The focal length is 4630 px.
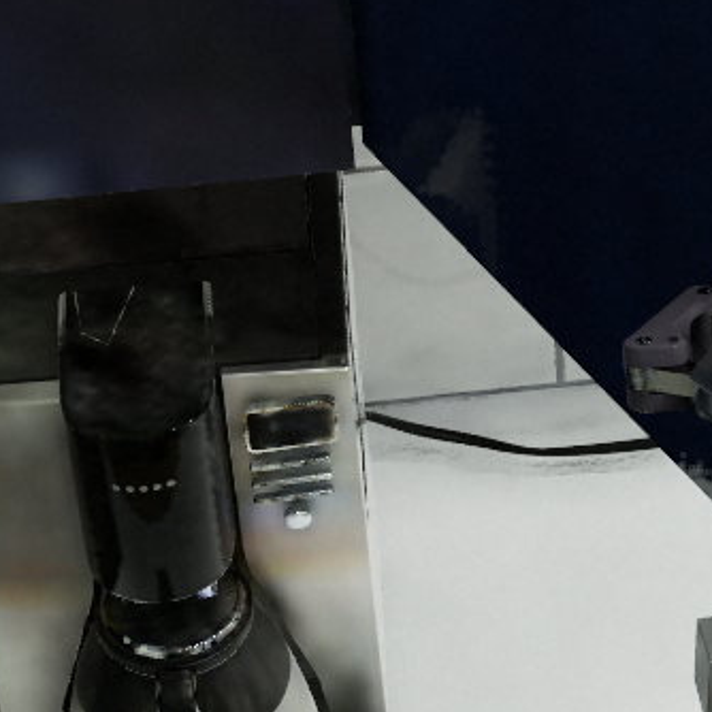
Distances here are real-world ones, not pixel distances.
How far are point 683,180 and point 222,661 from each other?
25.61 inches

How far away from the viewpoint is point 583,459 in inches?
109.71

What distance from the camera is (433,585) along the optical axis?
8.950 feet

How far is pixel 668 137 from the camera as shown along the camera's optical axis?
1876 millimetres

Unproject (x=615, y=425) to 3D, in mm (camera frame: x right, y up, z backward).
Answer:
(157, -42, -2803)

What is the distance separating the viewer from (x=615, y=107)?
190.7 centimetres

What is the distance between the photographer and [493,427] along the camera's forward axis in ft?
9.216

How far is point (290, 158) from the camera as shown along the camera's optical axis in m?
2.152

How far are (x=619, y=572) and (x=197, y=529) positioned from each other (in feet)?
1.350

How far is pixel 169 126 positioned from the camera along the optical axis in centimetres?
213.1

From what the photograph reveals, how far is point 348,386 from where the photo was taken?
2.368 meters

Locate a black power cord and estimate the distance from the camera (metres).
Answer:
(555, 452), 2.743 metres

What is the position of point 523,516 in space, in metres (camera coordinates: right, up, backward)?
(0.100, -0.096, -2.759)

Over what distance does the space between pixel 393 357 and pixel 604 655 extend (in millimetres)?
240

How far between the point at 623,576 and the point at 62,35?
751 mm
